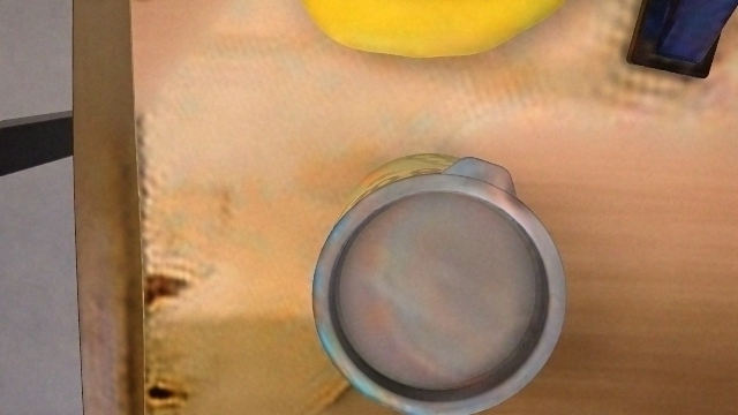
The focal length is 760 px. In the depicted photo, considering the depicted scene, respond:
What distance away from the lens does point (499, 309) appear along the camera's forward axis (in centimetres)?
20.8

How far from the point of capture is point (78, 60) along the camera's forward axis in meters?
0.261

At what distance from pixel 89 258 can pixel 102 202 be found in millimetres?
21

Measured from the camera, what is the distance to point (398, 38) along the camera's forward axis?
8.65 inches

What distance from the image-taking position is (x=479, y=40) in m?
0.221

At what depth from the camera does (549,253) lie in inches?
7.79

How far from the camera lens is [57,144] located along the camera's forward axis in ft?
2.133

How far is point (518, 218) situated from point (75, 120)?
0.159 metres

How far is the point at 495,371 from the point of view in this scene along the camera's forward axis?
212mm

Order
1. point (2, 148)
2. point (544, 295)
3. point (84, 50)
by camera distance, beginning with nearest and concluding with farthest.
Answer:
point (544, 295)
point (84, 50)
point (2, 148)

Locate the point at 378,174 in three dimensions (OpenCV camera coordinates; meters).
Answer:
(0.003, -0.010, 0.233)

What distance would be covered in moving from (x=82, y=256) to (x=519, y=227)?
16.0 centimetres

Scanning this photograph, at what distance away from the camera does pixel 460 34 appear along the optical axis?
0.719 ft

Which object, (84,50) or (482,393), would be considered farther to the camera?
(84,50)

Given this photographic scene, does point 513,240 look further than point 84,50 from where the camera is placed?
No

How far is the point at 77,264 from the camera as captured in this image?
0.900 feet

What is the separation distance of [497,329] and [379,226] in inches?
1.70

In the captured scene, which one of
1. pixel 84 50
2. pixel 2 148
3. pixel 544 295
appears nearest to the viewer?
pixel 544 295

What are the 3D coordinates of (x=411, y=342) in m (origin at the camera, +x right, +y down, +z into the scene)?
(0.012, 0.037, 0.211)

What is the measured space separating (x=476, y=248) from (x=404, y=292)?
2.3cm

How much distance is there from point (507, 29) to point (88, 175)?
0.152 metres

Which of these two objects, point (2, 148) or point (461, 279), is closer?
point (461, 279)

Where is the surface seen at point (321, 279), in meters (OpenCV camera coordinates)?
(-0.013, 0.019, 0.201)
